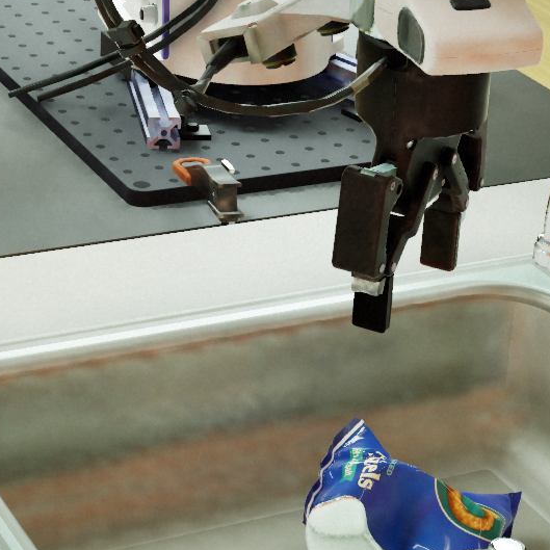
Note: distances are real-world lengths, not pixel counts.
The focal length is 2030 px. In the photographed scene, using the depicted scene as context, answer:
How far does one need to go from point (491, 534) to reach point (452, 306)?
0.651 ft

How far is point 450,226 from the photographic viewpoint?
1205 millimetres

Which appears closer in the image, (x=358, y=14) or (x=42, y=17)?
(x=358, y=14)

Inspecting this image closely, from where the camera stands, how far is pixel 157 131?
1.53 metres

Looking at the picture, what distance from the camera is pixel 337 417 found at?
4.344 feet

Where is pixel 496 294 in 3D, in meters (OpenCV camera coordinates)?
(0.146, 0.013, 1.340)

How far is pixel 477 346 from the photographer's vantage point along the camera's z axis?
135.5 centimetres

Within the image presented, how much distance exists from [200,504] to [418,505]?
0.15 meters

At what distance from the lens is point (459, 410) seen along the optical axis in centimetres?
136.5

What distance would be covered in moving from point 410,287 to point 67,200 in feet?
0.94

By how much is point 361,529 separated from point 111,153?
2.260ft

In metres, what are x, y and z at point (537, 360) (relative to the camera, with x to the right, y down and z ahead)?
(0.173, 0.056, 1.346)

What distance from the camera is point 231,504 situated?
4.191ft

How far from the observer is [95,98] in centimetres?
162.9

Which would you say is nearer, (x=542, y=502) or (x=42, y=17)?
(x=542, y=502)

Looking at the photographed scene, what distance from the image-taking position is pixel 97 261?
133.9 centimetres

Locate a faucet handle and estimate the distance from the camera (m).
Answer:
[341, 524], 0.884 m

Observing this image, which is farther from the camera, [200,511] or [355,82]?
[200,511]
